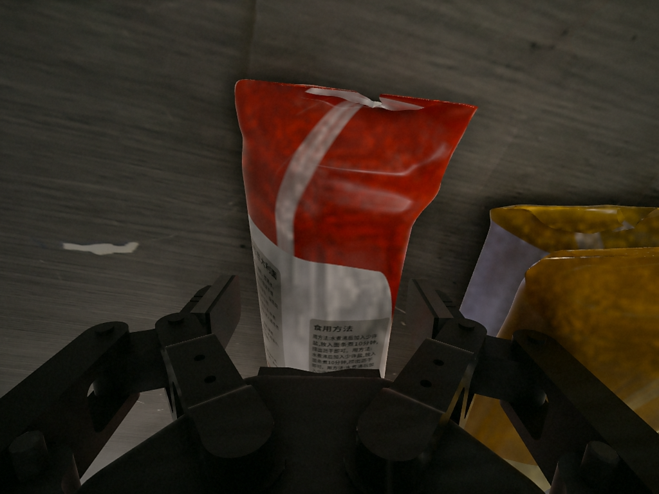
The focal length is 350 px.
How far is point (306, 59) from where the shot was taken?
105 mm

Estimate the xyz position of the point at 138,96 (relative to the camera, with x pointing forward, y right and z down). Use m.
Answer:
(0.112, -0.062, -0.049)

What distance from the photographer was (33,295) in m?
0.180

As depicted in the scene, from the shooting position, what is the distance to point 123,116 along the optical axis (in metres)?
0.117

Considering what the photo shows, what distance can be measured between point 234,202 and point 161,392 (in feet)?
0.622

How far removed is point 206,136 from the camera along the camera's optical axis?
122 millimetres

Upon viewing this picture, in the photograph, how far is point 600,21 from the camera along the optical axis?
0.099 metres

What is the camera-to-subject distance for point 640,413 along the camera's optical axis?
12.8 centimetres

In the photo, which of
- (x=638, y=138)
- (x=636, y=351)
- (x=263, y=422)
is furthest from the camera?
(x=638, y=138)

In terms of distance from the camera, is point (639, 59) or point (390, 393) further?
point (639, 59)

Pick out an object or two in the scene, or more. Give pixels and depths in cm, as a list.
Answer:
- red white pasta bag (316, 158): 9.6 cm

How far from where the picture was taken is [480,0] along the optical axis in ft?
0.313

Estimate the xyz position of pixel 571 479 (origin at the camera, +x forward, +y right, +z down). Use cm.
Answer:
(6.8, 4.7, 4.5)

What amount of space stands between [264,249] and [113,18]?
3.16 inches

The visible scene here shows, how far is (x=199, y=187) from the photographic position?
136mm

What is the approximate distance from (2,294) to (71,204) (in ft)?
0.283

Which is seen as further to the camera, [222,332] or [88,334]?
[222,332]

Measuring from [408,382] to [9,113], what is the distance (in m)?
0.151
